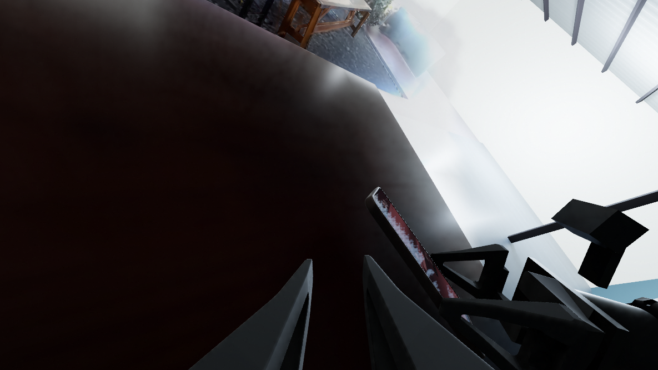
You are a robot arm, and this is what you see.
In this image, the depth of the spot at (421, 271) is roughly 179 millimetres.
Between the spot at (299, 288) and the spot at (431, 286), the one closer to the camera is the spot at (299, 288).
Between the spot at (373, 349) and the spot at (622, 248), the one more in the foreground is the spot at (373, 349).
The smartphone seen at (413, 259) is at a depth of 180 millimetres.
